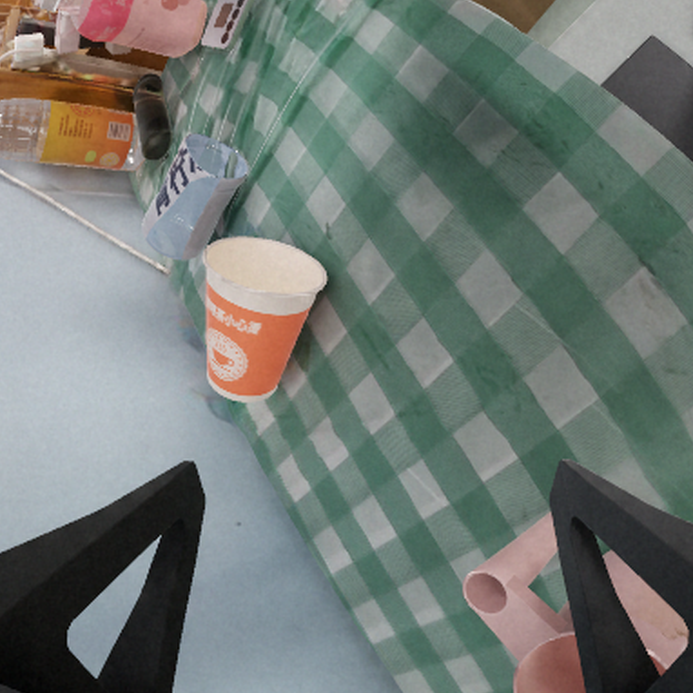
more distant of the plastic cup at (196,218) / the black cylinder at (158,129) = black cylinder
the pink drink bottle at (107,15) range from camera (centimeters) = 40.5
farther one between the surface at (663,423) and the orange paper cup at (251,358) = orange paper cup at (251,358)
